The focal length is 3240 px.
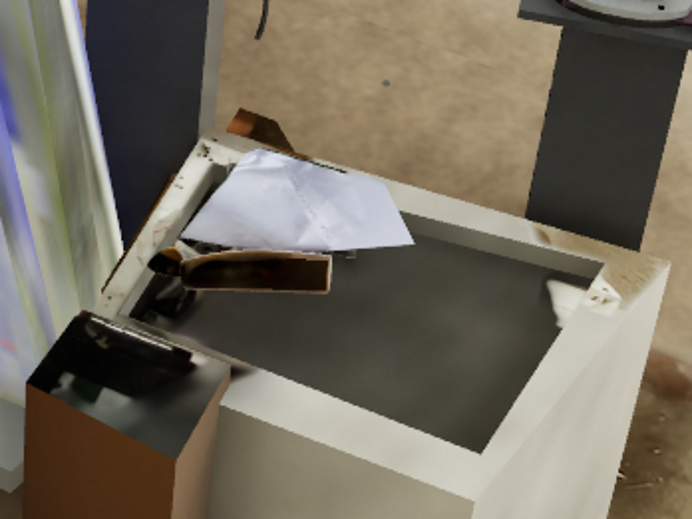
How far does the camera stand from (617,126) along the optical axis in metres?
3.429

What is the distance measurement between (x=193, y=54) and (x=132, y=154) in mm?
184

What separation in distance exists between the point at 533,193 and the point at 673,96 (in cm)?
22.3

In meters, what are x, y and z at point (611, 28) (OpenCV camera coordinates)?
(0.267, -0.232, 3.252)

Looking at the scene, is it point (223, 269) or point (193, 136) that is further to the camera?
point (193, 136)

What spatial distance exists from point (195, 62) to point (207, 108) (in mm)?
143

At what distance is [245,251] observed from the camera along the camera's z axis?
3346mm

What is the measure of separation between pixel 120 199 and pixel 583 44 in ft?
1.986

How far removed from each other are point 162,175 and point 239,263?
30.8 centimetres

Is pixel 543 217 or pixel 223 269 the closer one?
pixel 223 269

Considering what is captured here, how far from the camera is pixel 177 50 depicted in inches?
136.18

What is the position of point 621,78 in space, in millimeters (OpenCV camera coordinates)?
(287, -189, 3376)

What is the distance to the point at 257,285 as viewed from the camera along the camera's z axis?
3338mm

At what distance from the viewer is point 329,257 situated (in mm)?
3335

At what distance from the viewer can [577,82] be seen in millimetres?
3391

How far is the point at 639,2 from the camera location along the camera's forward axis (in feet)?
10.655

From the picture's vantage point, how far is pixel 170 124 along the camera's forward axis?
3.546 m

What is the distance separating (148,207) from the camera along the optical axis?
3655 millimetres

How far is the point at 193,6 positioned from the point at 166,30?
0.051m

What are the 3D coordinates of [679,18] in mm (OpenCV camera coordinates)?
(334, -242, 3252)
